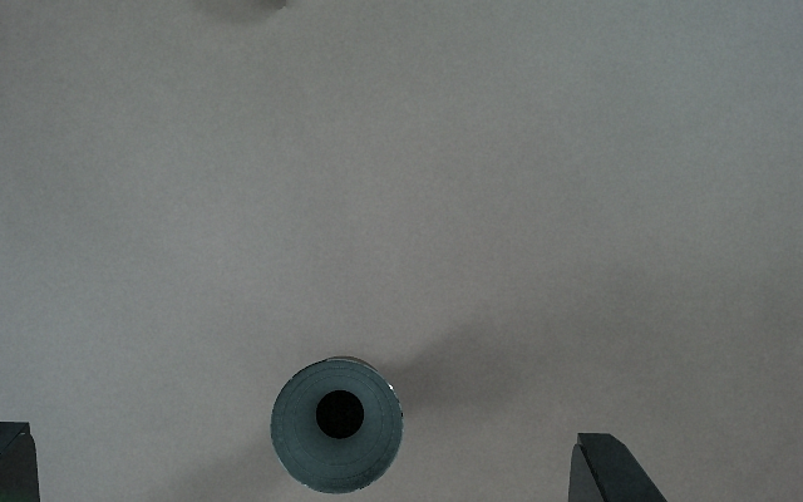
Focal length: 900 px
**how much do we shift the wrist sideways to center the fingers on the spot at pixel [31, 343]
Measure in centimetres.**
left 15.6

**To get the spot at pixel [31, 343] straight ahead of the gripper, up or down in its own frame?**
down

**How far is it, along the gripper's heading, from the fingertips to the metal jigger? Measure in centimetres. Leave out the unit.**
17.3

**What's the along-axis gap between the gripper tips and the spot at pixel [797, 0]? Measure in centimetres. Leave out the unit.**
32.4

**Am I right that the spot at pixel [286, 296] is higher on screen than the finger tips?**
yes

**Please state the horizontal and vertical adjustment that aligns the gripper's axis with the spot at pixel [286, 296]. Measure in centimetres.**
left 3.6, down 5.5

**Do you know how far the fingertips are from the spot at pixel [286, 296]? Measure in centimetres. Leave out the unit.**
27.7

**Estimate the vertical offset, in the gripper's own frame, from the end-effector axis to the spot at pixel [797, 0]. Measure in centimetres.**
up 8.3

